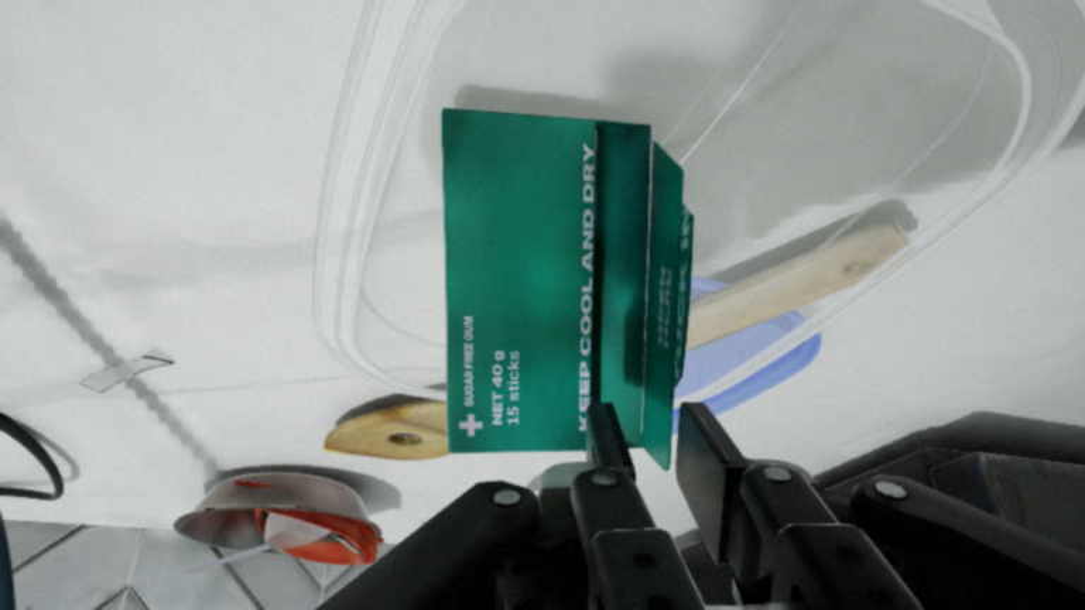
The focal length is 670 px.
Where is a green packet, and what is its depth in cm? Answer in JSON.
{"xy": [568, 225], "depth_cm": 17.8}
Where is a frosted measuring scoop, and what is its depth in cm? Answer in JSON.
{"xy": [280, 527], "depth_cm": 44.8}
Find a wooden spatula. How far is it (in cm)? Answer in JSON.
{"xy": [424, 415], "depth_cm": 32.7}
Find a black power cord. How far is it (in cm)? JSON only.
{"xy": [10, 425], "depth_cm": 35.3}
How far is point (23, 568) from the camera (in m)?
0.51
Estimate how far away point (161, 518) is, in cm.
53.1
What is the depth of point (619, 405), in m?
0.19
